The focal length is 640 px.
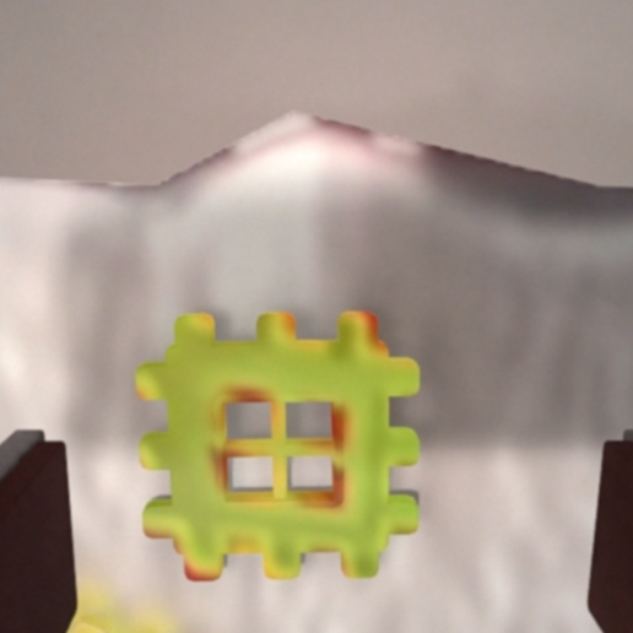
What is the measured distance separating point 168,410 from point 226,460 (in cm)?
1.5

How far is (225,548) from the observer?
0.420ft

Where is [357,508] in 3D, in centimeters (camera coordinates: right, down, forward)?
(0.8, 3.7, 12.7)

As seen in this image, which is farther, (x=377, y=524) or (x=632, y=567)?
(x=377, y=524)

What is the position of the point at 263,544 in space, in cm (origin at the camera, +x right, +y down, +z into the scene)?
(-1.1, 4.5, 12.8)

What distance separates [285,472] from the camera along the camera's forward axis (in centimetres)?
12.6

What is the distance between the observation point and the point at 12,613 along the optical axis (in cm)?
6.3

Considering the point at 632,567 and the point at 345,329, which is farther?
the point at 345,329

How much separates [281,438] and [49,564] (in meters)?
0.058

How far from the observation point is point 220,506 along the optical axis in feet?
0.413

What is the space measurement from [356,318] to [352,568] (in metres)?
0.050

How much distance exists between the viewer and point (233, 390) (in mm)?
123

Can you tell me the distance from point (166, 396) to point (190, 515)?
0.079 feet

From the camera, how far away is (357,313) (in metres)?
0.121

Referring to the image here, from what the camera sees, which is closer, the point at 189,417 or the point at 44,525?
the point at 44,525

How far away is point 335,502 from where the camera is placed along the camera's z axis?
12.6 centimetres

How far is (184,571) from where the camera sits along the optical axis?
129 mm
